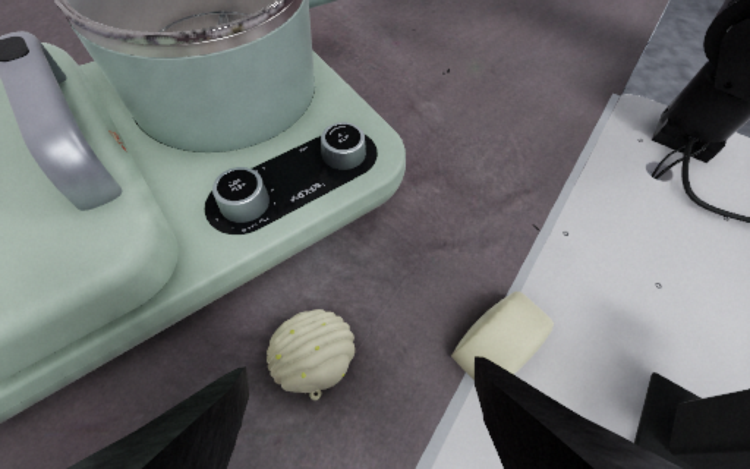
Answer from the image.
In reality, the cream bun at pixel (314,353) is 2 in wide.
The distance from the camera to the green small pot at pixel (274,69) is 10 in.
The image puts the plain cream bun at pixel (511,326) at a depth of 10 in.
